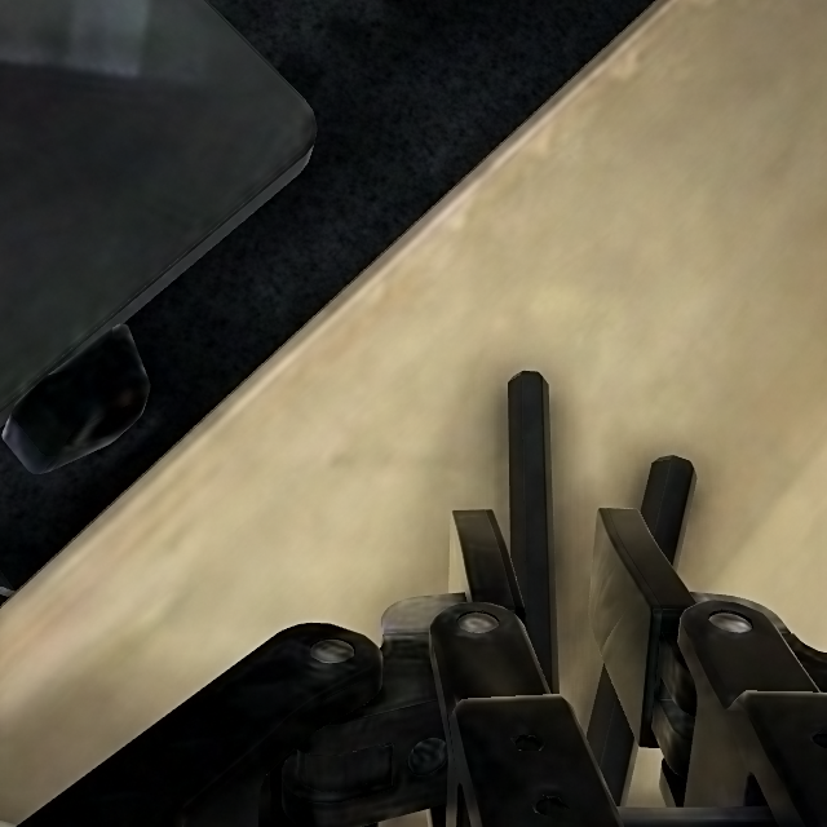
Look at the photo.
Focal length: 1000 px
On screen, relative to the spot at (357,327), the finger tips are lower.
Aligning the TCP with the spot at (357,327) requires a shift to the left.
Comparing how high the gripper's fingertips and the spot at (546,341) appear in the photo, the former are lower.
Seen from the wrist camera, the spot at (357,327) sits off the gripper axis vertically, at 2.6 cm up.
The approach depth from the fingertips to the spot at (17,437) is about 15.6 cm.
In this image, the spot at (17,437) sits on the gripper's left.
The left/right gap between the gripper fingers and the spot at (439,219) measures 1.1 cm left.
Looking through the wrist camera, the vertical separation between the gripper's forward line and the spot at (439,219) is 4.8 cm up.
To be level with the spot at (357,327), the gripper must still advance 6.6 cm.
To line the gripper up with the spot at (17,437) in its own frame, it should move 14.2 cm left and 2.9 cm down.
